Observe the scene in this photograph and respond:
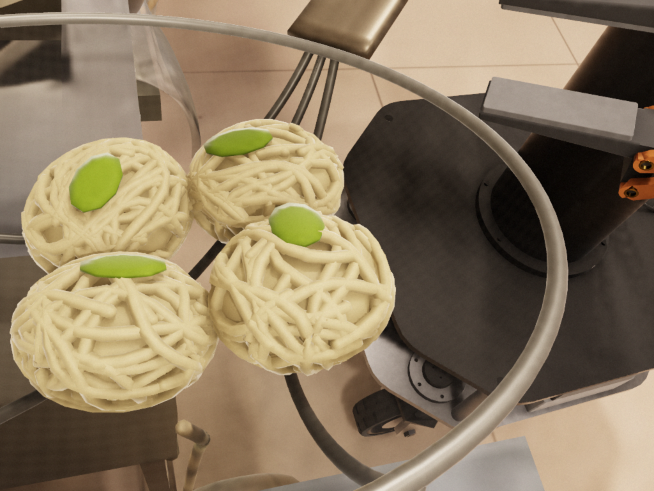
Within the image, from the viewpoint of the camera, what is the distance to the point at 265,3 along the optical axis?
155.8 cm

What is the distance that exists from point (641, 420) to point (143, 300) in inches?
48.91

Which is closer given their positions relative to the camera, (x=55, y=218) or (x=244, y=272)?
(x=244, y=272)

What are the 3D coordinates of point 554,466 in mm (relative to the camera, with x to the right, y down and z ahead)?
(403, 391, 1092)

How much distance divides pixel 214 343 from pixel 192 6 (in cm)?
150.0

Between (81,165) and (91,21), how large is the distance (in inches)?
3.27

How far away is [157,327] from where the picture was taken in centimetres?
15.2

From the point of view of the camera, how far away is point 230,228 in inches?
7.86

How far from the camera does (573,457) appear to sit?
1.107m

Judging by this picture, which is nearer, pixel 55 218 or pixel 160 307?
pixel 160 307

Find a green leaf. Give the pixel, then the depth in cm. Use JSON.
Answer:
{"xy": [297, 222], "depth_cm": 16.8}

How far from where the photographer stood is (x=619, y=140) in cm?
25.9

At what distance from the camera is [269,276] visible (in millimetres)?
159

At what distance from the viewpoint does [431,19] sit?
164.9 centimetres

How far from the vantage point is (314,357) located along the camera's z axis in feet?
0.504

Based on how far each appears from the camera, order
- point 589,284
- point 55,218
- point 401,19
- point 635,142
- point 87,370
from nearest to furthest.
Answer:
point 87,370 → point 55,218 → point 635,142 → point 589,284 → point 401,19

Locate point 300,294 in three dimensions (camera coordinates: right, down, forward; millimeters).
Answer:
(-7, 12, 152)

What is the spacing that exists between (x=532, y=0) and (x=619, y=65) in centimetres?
42.9

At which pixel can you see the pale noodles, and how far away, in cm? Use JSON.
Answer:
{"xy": [174, 337], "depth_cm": 15.4}
